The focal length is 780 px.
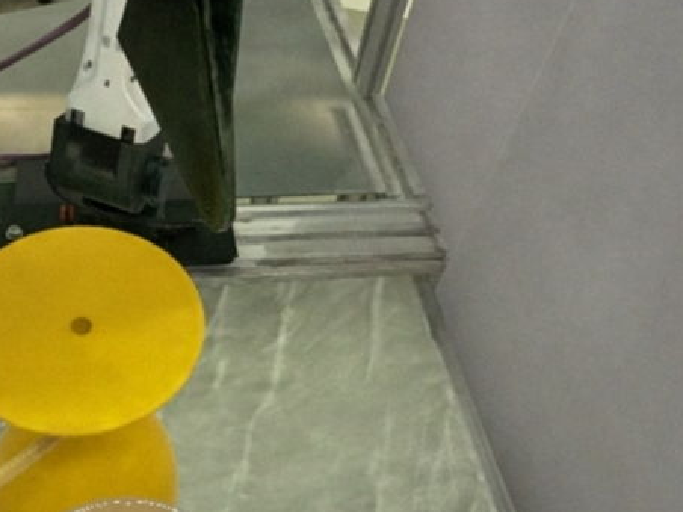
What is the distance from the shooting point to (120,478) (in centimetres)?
28.2

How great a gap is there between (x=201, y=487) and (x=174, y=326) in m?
0.359

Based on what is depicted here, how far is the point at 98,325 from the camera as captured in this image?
236mm

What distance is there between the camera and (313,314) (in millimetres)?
685

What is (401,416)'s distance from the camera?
63.9 cm

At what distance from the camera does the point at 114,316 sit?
0.239 m

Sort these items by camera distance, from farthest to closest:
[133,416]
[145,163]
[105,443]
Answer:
[145,163]
[105,443]
[133,416]

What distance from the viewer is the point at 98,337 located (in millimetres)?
233

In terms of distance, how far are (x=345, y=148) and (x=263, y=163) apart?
0.312 feet

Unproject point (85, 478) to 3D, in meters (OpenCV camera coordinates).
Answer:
(-0.090, 0.078, 0.274)

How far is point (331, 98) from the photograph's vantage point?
2.895 ft

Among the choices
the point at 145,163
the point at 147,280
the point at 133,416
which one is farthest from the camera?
the point at 145,163

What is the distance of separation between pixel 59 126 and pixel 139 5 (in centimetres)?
33.6

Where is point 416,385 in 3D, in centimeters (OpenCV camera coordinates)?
(6.1, 10.7, 66.1)

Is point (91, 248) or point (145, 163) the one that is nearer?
point (91, 248)

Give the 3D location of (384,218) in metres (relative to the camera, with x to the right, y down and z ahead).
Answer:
(0.042, -0.038, 0.780)

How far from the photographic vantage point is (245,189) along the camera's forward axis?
29.95 inches

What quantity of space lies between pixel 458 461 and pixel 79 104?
1.285 ft

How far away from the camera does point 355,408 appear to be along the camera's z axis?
0.634 m

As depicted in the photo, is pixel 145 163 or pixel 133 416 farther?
pixel 145 163

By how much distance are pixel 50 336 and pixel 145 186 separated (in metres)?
0.351

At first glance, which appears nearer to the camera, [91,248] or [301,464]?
[91,248]

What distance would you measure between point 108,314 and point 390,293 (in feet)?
1.623
